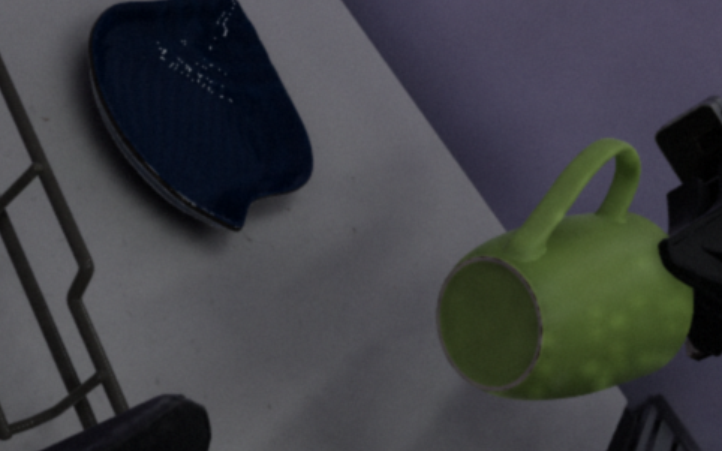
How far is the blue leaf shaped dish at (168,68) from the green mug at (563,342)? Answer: roughly 15 in
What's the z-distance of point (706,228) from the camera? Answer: roughly 17 in
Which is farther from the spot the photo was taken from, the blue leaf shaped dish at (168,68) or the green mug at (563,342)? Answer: the blue leaf shaped dish
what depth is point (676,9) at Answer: roughly 32 in
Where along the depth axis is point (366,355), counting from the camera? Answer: roughly 25 in
